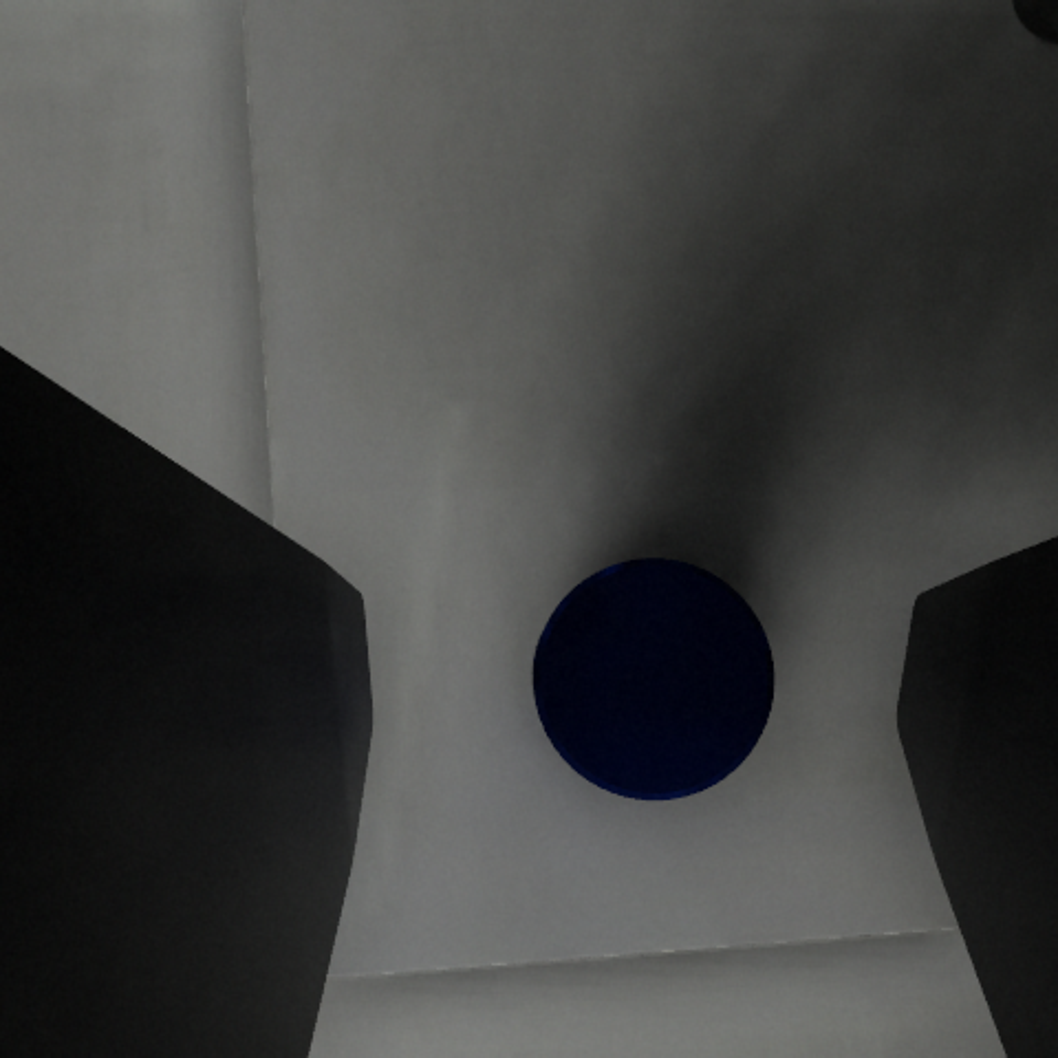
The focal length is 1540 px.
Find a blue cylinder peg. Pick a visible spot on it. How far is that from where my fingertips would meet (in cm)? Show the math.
Where the fingertips would meet: at (637, 652), depth ≈ 10.9 cm
Blue cylinder peg: at (633, 653), depth ≈ 10.0 cm
Forward = object depth − fingertip depth = 10.0 − 10.9 = -0.9 cm
Right of the fingertips ≈ -0.1 cm
Down from the fingertips ≈ -0.1 cm
Straight-line distance = √(forward² + right² + down²) = √((-0.9)² + (-0.1)² + (-0.1)²) = 0.9 cm
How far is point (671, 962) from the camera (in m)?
0.15
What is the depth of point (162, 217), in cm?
15.3
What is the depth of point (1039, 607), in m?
0.08
